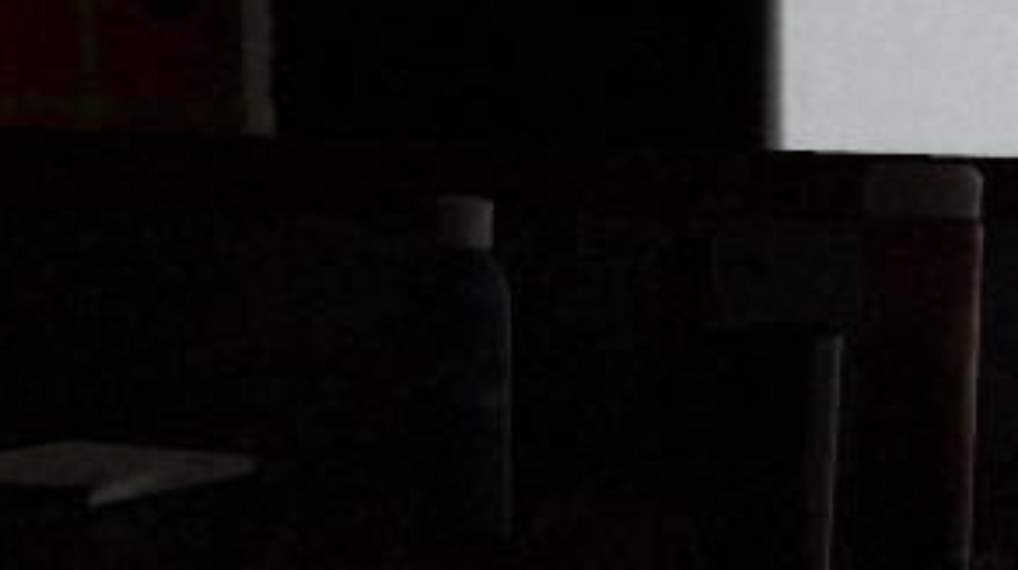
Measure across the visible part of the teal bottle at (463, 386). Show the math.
Real size ≈ 14.5 cm
Edges: (463, 249), (463, 544)
Size in pixels = 544 - 249 = 295 px
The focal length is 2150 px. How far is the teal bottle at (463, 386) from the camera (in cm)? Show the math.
Depth = focal length * real size / size in pixels = 2150 * 14.5 / 295 = 105.7 cm
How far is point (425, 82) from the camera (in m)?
1.176
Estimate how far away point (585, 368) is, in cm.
124.5
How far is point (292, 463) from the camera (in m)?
1.163
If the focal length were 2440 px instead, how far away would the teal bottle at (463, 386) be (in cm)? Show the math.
Depth = focal length * real size / size in pixels = 2440 * 14.5 / 295 = 119.9 cm
